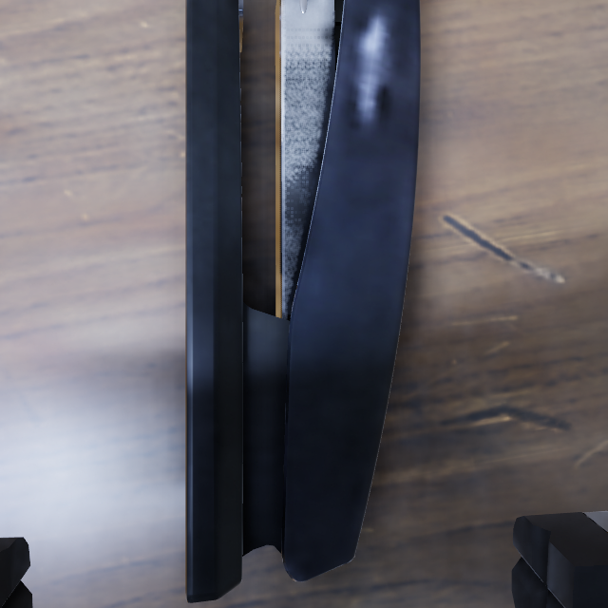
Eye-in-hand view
The black stapler at pixel [256, 472] — depth? (in inches) Just the number.
Answer:
4.8
Compare pixel [418, 406] with pixel [309, 142]: which one is closer to the camera?
Answer:
pixel [309, 142]
is pixel [234, 244] closer than 3 in to the camera
(Y/N)
Answer:
N
In this picture, how far from the camera is pixel [178, 186]? (in inches) Just the number.
Answer:
6.2
Is distance camera to pixel [97, 312] smaller than 2 in? (Y/N)
Answer:
N
